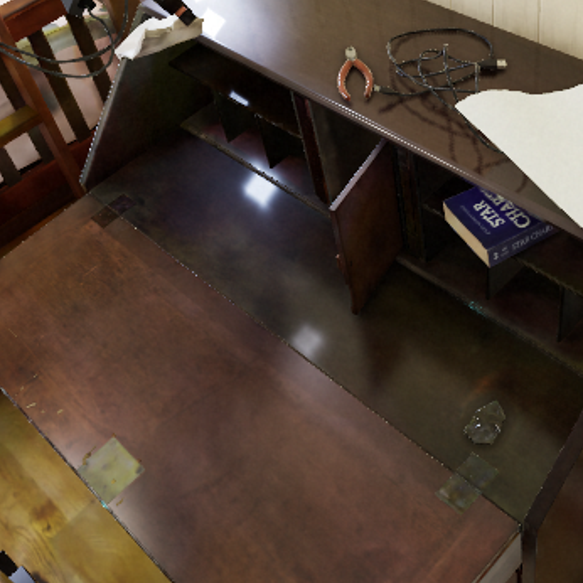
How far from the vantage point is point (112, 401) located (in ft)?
4.080

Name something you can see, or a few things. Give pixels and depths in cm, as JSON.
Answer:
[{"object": "translucent wrapper", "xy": [486, 427], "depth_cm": 108.4}, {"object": "small cubby door", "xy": [363, 245], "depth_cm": 117.5}, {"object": "crumpled paper", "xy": [162, 32], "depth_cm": 125.8}, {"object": "black cable", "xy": [491, 63], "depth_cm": 114.2}]

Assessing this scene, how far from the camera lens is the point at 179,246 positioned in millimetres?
1407

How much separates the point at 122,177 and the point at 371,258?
567 mm

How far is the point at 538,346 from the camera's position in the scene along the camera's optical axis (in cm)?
114.7

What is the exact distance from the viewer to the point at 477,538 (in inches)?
39.44

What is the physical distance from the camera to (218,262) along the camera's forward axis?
1368 mm

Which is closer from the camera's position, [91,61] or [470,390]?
[470,390]

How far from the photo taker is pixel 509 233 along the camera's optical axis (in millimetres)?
1072

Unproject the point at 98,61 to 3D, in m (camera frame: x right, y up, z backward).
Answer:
(-0.458, 0.547, -1.990)

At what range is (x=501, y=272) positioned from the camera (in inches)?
46.82

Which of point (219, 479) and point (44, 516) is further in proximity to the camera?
point (44, 516)

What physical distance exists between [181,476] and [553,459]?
490mm

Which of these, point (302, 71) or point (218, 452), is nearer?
point (218, 452)

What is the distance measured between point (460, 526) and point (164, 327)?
547mm

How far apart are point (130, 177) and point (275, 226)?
324 mm

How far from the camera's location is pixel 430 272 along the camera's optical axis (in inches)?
49.72

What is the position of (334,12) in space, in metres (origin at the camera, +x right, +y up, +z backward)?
(0.068, 0.444, -1.313)
